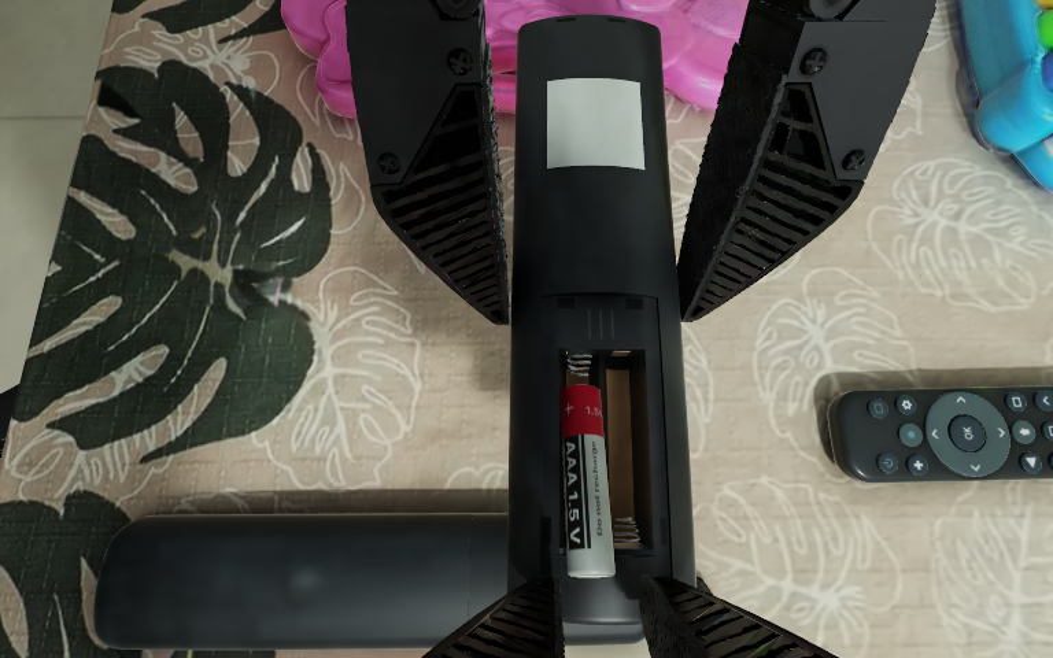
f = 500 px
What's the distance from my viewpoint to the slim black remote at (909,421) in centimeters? About 20.6cm from the camera.
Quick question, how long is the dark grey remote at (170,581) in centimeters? Around 13.4cm, longest side.
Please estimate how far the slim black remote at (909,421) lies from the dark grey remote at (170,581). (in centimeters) Roughly 29.2cm.
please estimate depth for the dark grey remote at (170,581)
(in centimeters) It's about 18.1cm away.
